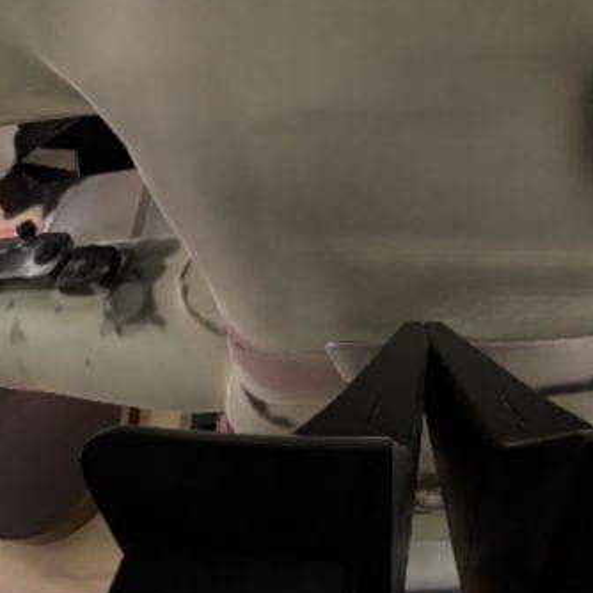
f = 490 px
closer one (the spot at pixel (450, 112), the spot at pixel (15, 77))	the spot at pixel (450, 112)
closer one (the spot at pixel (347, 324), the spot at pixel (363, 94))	the spot at pixel (363, 94)
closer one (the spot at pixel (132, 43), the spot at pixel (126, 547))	the spot at pixel (126, 547)
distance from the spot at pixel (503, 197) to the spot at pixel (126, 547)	3.4 inches
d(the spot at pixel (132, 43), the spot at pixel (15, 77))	1.7 inches
